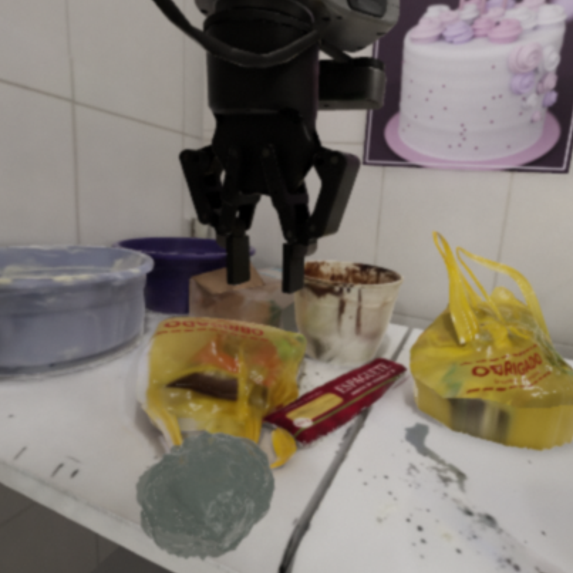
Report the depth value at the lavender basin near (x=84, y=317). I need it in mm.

590 mm

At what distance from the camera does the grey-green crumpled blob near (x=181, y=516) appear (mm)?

305 mm

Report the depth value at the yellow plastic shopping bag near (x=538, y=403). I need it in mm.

406 mm

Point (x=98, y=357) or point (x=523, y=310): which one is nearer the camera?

Point (x=523, y=310)

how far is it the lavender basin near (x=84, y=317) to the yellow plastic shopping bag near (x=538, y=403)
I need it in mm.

638 mm

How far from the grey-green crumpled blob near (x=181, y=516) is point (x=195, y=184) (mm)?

259 mm

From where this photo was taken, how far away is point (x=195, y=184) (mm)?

285 mm

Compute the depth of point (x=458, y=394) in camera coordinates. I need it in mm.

444 mm

